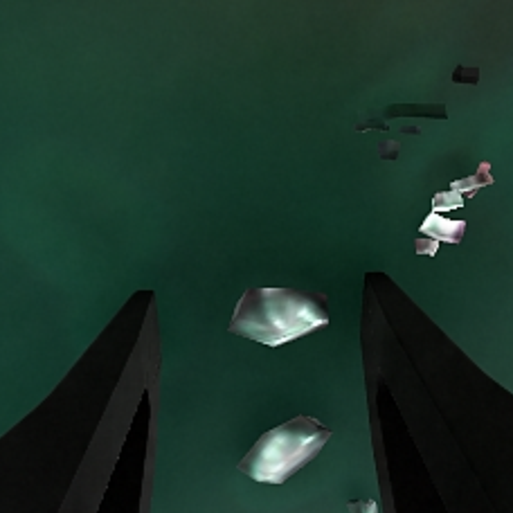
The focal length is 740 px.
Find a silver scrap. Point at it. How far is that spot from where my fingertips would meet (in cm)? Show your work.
Where the fingertips would meet: pixel (258, 309), depth ≈ 11.7 cm
Silver scrap: pixel (282, 304), depth ≈ 11.2 cm
Ahead = object depth - fingertip depth = 11.2 - 11.7 = -0.5 cm
Right of the fingertips ≈ 0.3 cm
Down from the fingertips ≈ -0.2 cm
Straight-line distance = √(ahead² + right² + down²) = √((-0.5)² + 0.3² + (-0.2)²) = 0.6 cm
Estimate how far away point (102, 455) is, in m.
0.08
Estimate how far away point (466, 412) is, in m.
0.07
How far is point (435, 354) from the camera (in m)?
0.08
